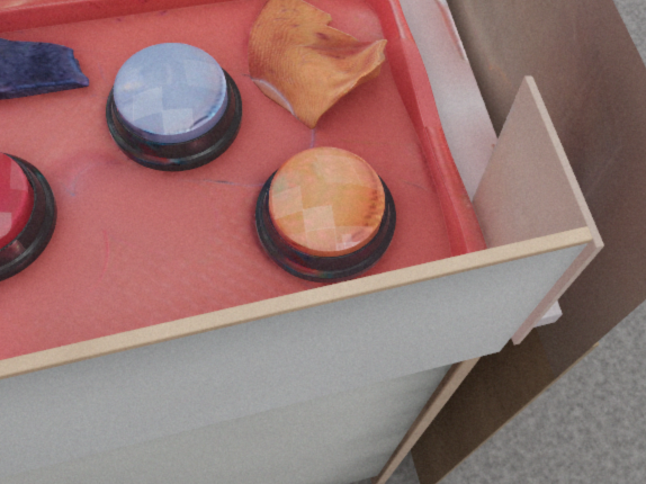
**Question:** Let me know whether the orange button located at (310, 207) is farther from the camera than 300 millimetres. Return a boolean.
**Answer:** True

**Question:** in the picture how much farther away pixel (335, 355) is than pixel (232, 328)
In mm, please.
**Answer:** 83 millimetres.

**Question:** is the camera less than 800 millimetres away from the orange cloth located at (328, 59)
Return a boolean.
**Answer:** True

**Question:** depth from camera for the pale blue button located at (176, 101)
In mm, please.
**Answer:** 520 millimetres.

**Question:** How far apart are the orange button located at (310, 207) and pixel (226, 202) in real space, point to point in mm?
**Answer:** 66 millimetres.

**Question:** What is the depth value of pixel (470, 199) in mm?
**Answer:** 550 millimetres.

